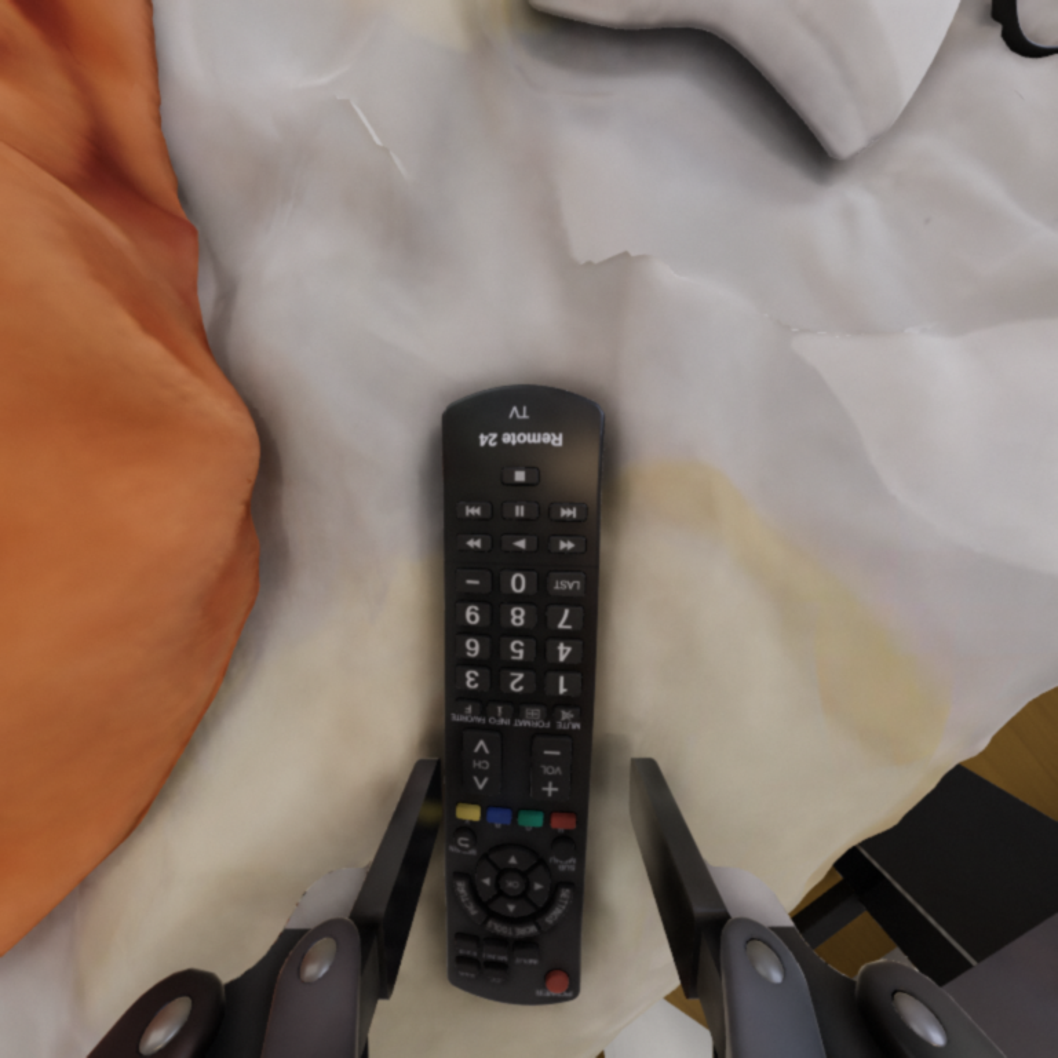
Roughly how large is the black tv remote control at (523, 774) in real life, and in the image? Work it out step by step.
Physical size ≈ 21.3 cm
Endpoints: (523, 384), (523, 1005)
Size in pixels = 1005 - 384 = 621 px
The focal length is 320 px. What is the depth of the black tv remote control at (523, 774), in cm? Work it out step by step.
Depth = focal length · physical size / size in pixels = 320 · 21.3 / 621 = 11.0 cm
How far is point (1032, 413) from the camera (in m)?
0.111
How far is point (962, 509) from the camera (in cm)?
11.5
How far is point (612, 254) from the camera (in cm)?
10.1
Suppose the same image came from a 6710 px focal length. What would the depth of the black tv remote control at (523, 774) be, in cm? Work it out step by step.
Depth = focal length · physical size / size in pixels = 6710 · 21.3 / 621 = 230.1 cm
